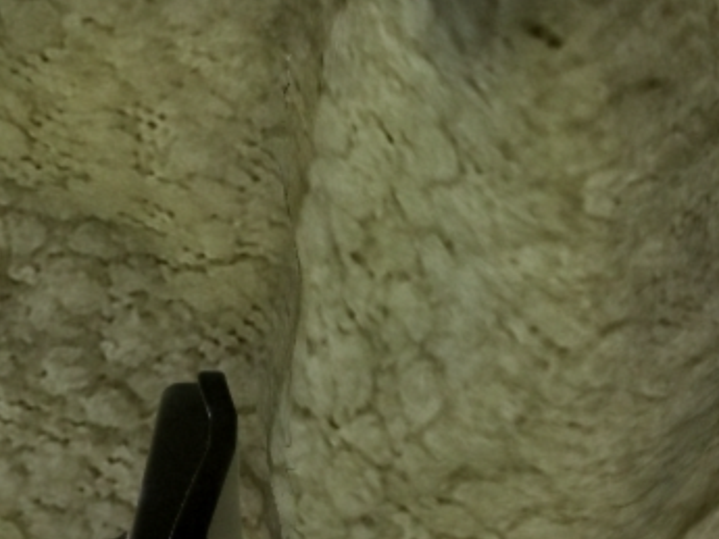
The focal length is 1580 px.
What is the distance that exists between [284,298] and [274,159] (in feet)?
0.10

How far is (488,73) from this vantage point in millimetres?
208

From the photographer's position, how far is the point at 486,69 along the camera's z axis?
0.681 ft

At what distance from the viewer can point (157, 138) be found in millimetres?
283

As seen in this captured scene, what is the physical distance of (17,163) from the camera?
29.3 cm

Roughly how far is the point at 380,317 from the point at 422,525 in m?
0.04

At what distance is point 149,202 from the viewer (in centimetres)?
29.4

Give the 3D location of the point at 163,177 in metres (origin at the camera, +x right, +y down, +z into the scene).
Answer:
(-0.036, -0.017, 0.289)

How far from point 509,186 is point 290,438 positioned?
76mm

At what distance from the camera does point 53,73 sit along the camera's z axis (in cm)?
27.3

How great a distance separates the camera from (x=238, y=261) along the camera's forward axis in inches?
11.90

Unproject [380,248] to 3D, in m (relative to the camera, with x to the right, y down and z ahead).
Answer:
(0.003, -0.003, 0.250)

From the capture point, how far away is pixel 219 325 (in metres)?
0.31

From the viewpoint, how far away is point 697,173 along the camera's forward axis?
22.5 centimetres

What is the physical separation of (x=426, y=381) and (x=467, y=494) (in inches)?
0.77

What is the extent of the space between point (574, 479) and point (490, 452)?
0.045 ft

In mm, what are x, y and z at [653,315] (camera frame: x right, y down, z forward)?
(44, 7, 235)
